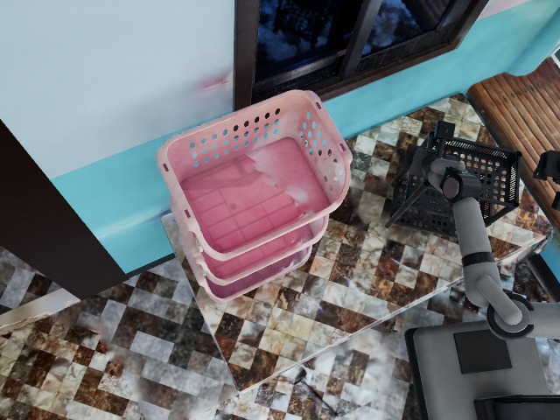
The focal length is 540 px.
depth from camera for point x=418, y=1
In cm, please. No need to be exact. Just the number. 129
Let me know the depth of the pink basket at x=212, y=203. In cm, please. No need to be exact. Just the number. 119
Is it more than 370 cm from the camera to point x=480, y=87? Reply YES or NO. NO.
